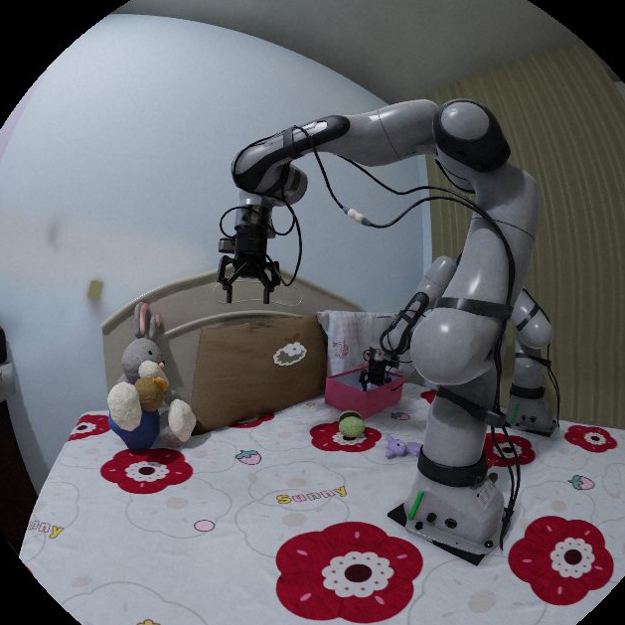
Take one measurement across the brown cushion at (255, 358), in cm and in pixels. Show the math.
Physical size: about 34.1 cm
Opposite edges: (250, 322), (263, 415)
Size in pixels = sqrt((263 - 250)^2 + (415 - 322)^2) = 94 px
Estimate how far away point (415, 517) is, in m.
0.38
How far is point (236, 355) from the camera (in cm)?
88.1
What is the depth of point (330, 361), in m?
1.17
